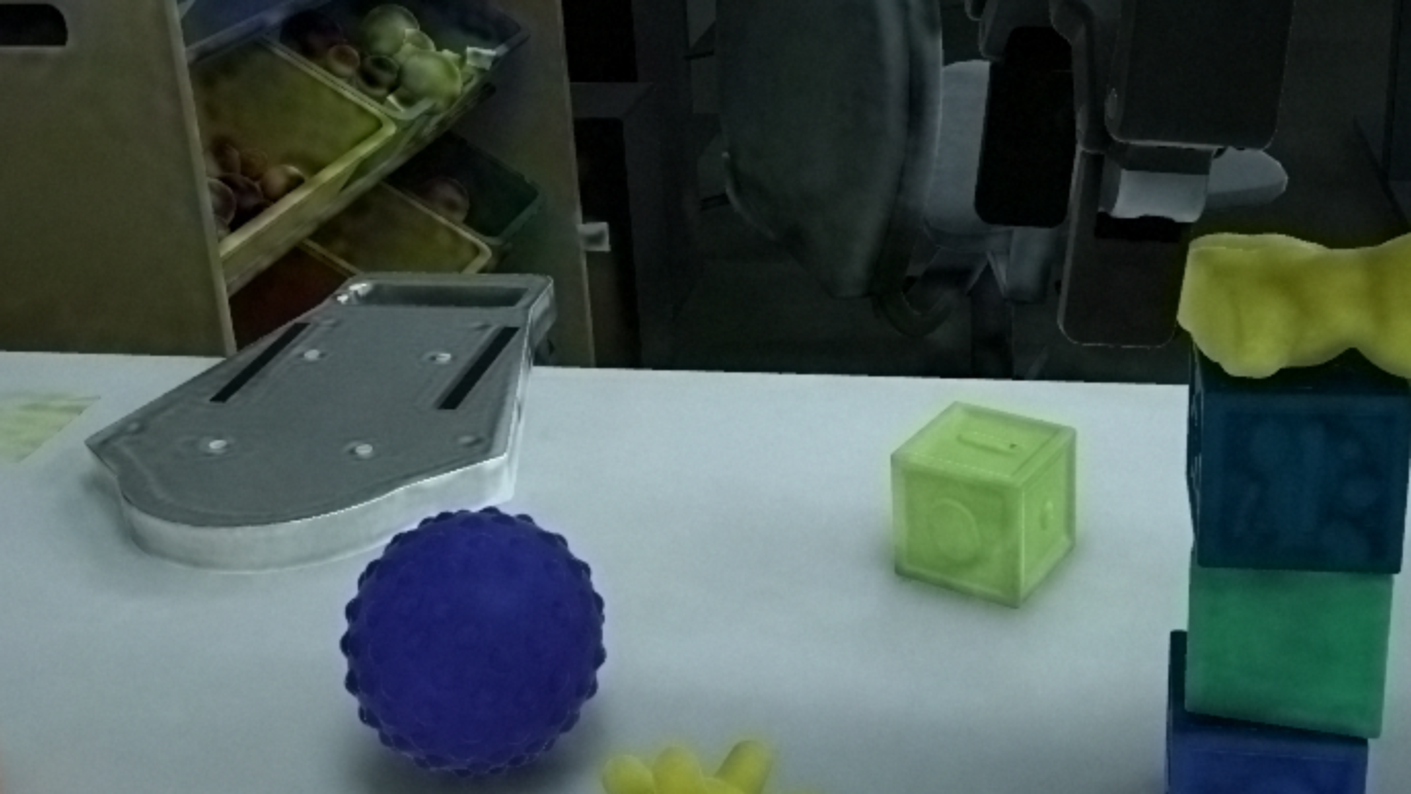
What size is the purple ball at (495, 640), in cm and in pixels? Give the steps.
True size ≈ 8.2 cm
Opposite edges: (339, 647), (602, 636)
Size in the image = √((602 − 339)² + (647 − 636)²) = 263 px
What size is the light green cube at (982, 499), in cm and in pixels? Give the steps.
True size ≈ 7.4 cm
Opposite edges: (961, 594), (1003, 411)
Size in the image = √((1003 − 961)² + (594 − 411)²) = 188 px
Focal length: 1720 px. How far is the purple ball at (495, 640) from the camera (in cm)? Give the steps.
Depth = focal length × true size ÷ size in the image = 1720 × 8.2 ÷ 263 = 53.6 cm
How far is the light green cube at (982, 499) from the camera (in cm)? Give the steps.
Depth = focal length × true size ÷ size in the image = 1720 × 7.4 ÷ 188 = 67.7 cm
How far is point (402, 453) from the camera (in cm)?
74.2
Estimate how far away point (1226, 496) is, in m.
0.461
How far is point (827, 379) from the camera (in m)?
0.848
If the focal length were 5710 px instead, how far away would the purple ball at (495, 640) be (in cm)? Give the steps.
Depth = focal length × true size ÷ size in the image = 5710 × 8.2 ÷ 263 = 178.0 cm
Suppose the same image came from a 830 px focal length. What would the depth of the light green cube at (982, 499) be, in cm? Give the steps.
Depth = focal length × true size ÷ size in the image = 830 × 7.4 ÷ 188 = 32.7 cm
